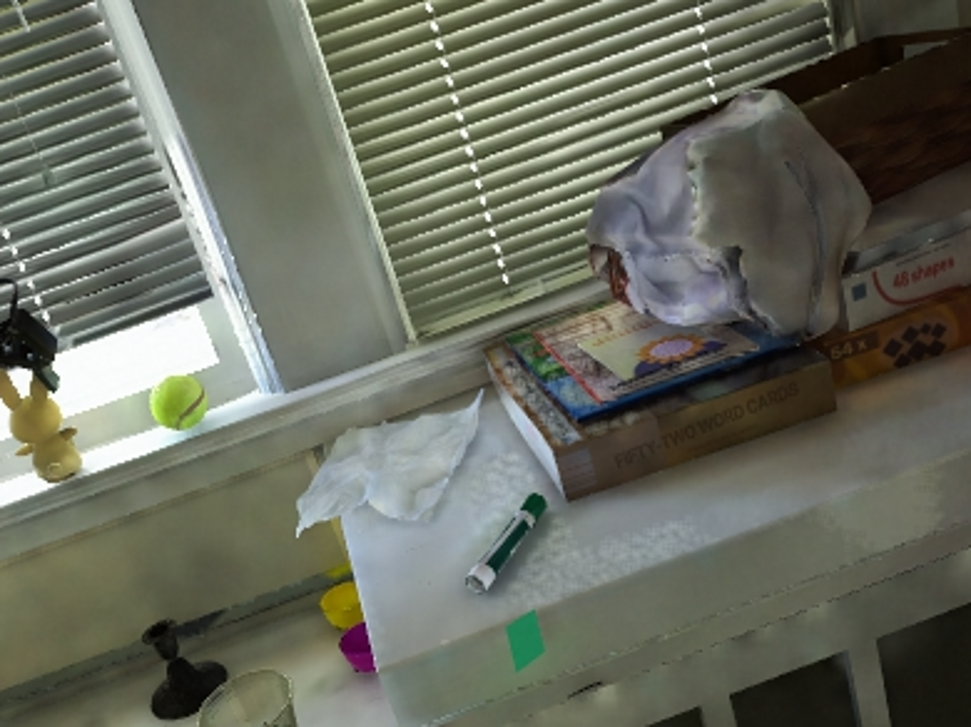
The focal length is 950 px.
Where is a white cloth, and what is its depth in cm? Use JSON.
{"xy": [778, 168], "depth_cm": 81.4}
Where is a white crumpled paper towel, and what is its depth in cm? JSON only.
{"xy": [417, 469], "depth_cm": 94.6}
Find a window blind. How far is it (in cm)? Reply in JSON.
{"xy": [80, 113], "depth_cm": 98.3}
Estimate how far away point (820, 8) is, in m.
1.057
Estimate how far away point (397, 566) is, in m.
0.828
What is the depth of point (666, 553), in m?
0.722
